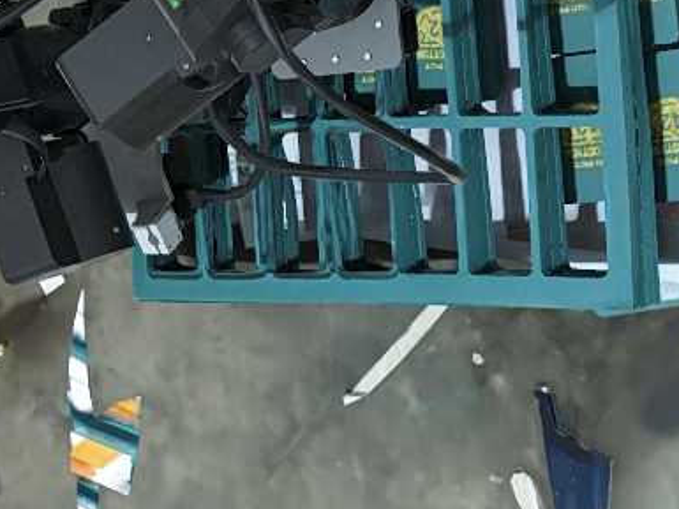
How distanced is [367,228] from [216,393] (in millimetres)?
163

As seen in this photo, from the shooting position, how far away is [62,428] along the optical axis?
171.5 centimetres

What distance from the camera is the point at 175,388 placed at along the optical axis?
5.441 ft

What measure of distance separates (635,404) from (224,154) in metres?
0.28

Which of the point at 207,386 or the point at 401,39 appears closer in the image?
the point at 401,39

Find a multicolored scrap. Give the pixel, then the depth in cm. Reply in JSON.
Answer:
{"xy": [92, 442], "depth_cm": 169.7}

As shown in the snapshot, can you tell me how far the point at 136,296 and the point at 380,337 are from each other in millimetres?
145

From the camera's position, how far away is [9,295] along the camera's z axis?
5.639ft

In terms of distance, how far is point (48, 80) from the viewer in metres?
1.35

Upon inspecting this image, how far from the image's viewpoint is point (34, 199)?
1.34 meters

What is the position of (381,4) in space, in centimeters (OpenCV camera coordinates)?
(2.0, -11.8, 126.9)

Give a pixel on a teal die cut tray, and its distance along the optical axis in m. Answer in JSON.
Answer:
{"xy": [630, 212], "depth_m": 1.378}

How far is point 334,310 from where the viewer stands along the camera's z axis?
158.2cm

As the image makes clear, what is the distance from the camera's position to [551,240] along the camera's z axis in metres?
1.42

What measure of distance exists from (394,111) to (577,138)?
10.1 centimetres

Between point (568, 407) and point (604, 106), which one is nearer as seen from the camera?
point (604, 106)

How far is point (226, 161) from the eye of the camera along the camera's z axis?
1544 mm

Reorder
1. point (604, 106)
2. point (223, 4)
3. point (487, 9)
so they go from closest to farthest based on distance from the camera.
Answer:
point (223, 4)
point (604, 106)
point (487, 9)

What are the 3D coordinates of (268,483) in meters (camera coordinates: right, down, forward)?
(-0.043, 0.139, 1.632)
